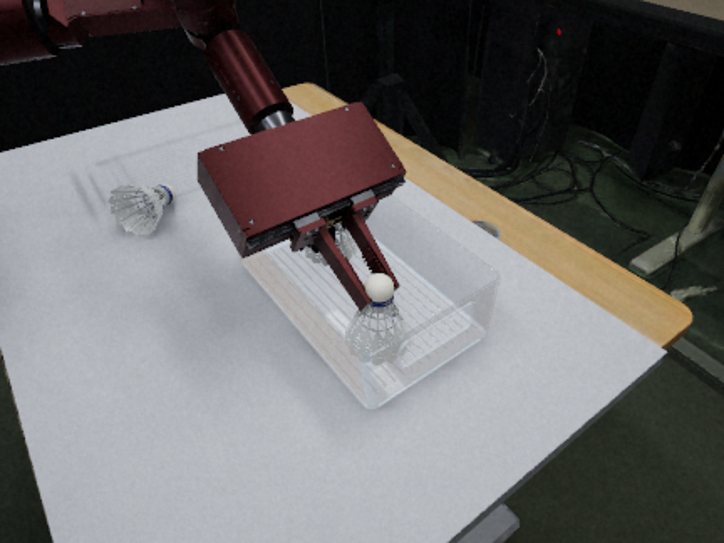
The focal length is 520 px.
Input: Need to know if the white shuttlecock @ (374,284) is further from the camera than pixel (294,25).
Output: No
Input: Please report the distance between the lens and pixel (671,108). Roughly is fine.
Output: 6 feet
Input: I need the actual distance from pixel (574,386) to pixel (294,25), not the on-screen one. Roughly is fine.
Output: 6 feet
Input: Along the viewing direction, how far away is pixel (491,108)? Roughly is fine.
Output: 6 feet
